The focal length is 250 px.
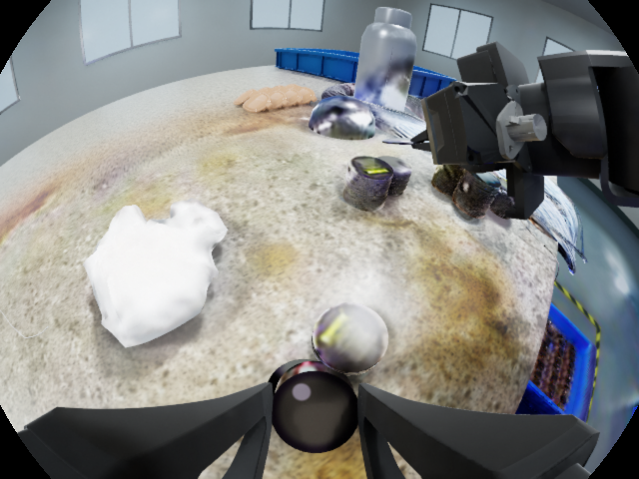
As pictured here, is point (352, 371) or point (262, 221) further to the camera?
point (262, 221)

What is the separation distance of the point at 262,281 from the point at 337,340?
0.201 ft

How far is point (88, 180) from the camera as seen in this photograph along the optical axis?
0.225 meters

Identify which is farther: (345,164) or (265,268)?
(345,164)

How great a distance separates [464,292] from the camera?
0.156m

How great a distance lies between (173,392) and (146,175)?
24.1 cm

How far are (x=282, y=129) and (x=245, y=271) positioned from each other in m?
0.251

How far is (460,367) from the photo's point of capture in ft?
0.384

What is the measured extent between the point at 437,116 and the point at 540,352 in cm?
103.2

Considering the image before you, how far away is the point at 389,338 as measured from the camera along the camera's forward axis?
0.429 feet

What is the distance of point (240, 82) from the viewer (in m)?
0.613

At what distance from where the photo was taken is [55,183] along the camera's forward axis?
22.2 cm

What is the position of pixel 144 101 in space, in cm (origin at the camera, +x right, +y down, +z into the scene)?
(-51.4, -40.5, 51.9)

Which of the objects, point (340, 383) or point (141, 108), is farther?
point (141, 108)

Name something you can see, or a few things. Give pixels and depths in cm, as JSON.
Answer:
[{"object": "steel bowl", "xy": [346, 115], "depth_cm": 30.1}, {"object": "bottle", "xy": [392, 61], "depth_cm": 35.4}, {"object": "round disc", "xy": [349, 329], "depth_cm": 12.5}, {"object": "blue bin", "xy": [537, 395], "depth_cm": 44.3}, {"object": "white crumpled paper", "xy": [137, 295], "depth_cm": 10.0}]

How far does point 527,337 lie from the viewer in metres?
0.128

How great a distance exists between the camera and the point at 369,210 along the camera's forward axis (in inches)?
8.19

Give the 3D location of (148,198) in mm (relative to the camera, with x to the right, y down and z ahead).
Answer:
(-170, -41, 203)
